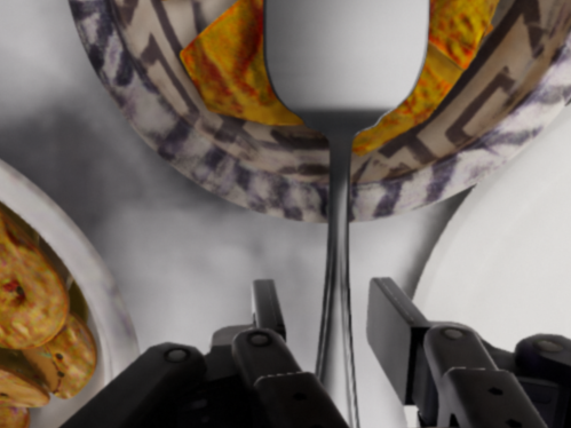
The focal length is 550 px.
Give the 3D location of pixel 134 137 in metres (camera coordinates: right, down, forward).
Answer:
(-0.054, -0.027, 0.191)

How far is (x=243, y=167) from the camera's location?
158mm

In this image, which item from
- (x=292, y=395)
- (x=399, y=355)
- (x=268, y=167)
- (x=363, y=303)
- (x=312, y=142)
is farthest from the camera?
(x=363, y=303)

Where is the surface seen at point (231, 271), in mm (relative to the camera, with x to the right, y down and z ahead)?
(-21, 22, 207)

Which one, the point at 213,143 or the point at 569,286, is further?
the point at 569,286

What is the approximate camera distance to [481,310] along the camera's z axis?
0.22 metres

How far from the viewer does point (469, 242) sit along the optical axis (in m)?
0.20

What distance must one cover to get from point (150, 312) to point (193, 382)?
105 mm

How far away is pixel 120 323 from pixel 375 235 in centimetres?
10.4

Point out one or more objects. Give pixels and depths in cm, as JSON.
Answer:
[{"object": "golden-brown snack", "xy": [34, 316], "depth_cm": 16.5}, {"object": "corn chip", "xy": [453, 26], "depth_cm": 17.2}]

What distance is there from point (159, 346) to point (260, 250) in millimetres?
92

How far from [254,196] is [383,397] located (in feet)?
0.38

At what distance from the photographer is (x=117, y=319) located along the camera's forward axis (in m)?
0.14

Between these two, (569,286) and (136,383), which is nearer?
(136,383)

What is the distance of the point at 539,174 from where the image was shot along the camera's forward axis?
19.3cm

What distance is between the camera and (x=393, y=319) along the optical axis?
0.15 meters

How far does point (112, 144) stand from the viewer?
0.626 feet

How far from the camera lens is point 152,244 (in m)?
0.20
